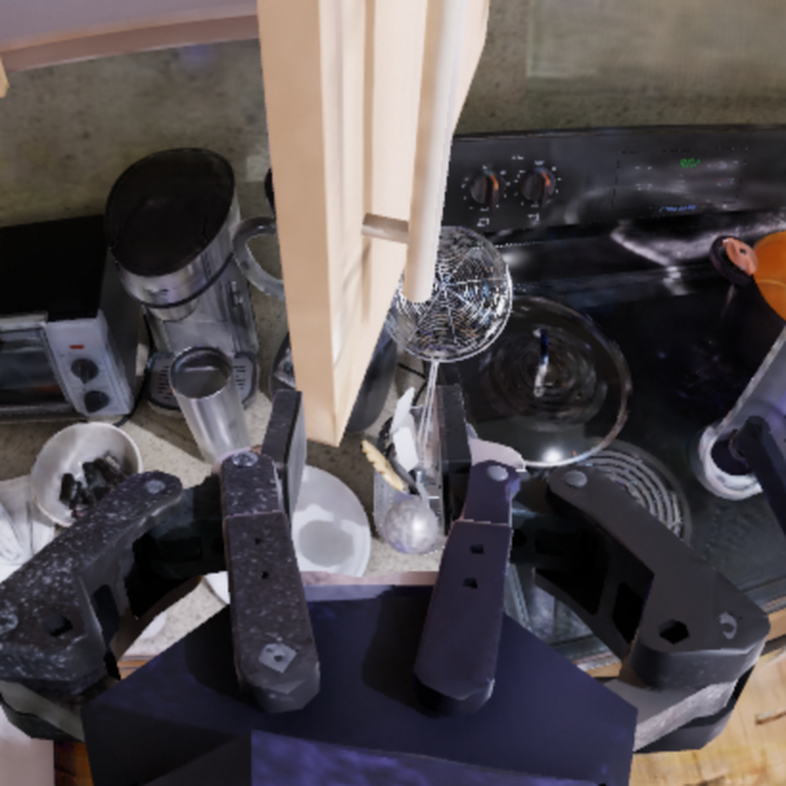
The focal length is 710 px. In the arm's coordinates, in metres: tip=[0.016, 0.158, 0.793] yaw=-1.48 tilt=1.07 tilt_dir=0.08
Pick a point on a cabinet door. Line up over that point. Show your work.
Cabinet door: at (355, 183)
Where the gripper would land: (366, 729)
Gap right in the picture: about -0.005 m
Gap up in the picture: about 0.088 m
Picture right, in the arm's axes = (cos(yaw), sin(yaw)) = (cos(-1.48), sin(-1.48)) = (0.091, -0.996)
Picture up, in the arm's axes = (-sin(yaw), cos(yaw)) = (0.996, 0.091)
Move = gap right * picture right + gap up * picture up = -0.005 * (0.091, -0.996) + 0.088 * (0.996, 0.091) = (0.087, 0.013) m
Target = tip + move = (0.016, 0.158) + (0.087, 0.013) = (0.103, 0.171) m
Length of the move = sqrt(0.087^2 + 0.013^2) = 0.088 m
Lined up before moving (within 0.02 m)? 0.088 >= 0.02, so no
